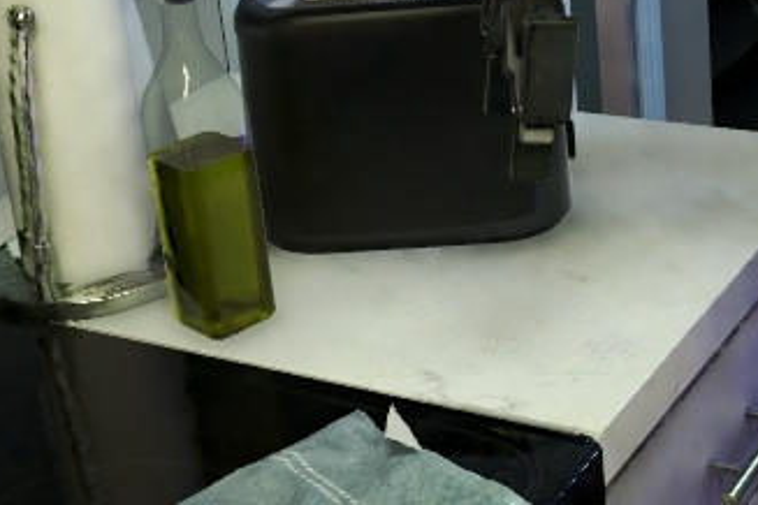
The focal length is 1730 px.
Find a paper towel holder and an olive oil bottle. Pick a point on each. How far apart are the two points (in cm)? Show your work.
Paper towel holder: pixel (49, 304), depth ≈ 123.6 cm
Olive oil bottle: pixel (177, 123), depth ≈ 113.4 cm
Offset in the image plane ≈ 16.8 cm
Depth offset = 123.6 − 113.4 = 10.2 cm
Straight-line distance = √(offset in the image plane² + depth offset²) = √(16.8² + 10.2²) = 19.7 cm
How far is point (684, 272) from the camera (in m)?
1.22
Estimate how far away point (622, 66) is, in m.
2.18
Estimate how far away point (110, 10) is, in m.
1.22
